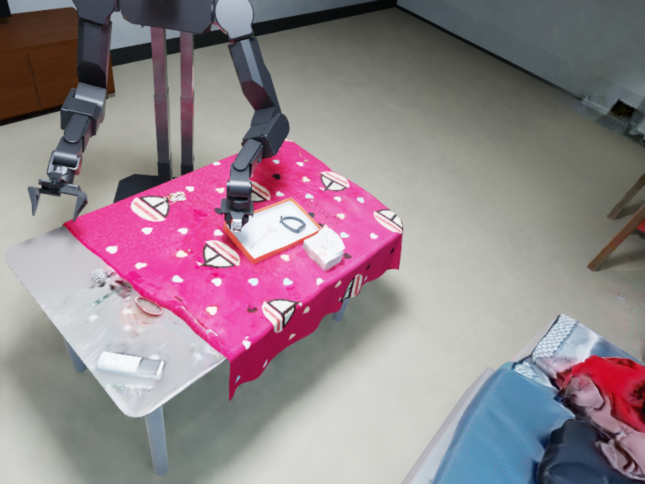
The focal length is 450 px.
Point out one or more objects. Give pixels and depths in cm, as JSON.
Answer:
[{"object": "tissue pack", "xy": [319, 250], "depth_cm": 152.9}]

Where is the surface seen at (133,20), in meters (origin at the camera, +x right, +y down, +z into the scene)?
(-0.571, -0.667, 1.356)

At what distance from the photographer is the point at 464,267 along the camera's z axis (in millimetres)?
2717

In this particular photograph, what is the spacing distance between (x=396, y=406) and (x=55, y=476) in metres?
1.33

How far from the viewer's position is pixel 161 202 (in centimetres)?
160.5

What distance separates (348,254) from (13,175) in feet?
6.66

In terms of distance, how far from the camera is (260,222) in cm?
163.8

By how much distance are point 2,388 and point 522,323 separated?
2.46 meters

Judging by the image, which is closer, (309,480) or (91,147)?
(309,480)

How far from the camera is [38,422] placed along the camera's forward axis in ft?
5.45

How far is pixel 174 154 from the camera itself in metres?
2.88

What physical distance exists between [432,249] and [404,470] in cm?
133.9

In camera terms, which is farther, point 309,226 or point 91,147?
point 91,147

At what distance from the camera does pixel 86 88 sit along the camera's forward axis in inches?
59.29

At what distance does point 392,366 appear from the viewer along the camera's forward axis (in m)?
2.14

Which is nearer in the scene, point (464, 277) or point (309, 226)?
point (309, 226)

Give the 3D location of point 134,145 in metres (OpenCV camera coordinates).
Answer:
(-1.194, -0.611, 2.862)

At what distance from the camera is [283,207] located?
1.72m
